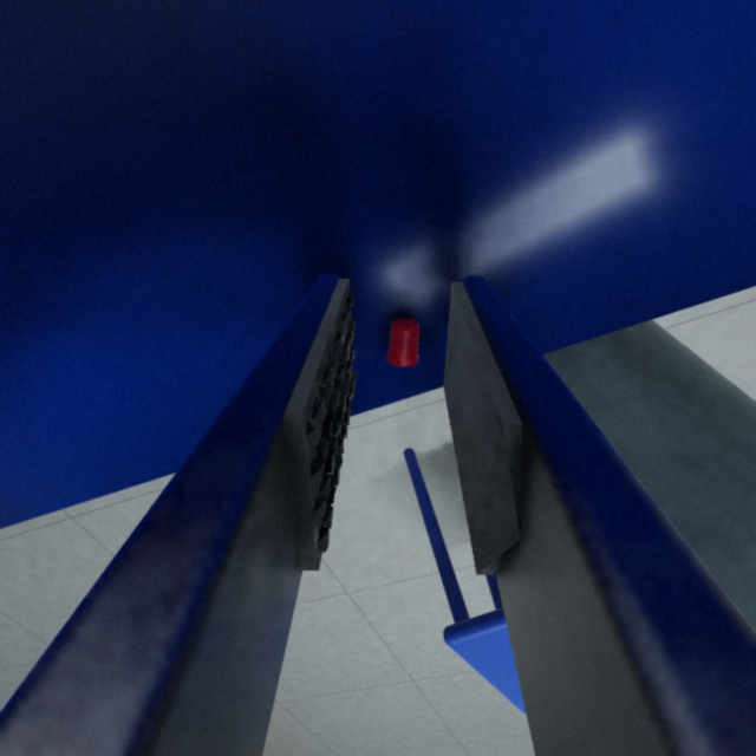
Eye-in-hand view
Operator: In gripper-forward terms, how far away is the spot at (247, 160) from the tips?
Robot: Approx. 1.7 cm
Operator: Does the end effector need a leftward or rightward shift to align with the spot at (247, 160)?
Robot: Left
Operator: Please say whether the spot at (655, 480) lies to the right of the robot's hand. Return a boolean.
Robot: True
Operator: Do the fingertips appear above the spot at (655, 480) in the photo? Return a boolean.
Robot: True
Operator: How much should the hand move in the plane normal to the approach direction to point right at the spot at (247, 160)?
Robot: Left by 3.4 cm, then up by 3.3 cm
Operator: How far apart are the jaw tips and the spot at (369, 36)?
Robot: Approx. 5.7 cm
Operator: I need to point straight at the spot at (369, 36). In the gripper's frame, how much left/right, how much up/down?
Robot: Left by 0.7 cm, then up by 5.4 cm
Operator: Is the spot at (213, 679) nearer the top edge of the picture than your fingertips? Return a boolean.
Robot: False
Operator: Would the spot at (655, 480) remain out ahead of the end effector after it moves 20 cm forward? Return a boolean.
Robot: False
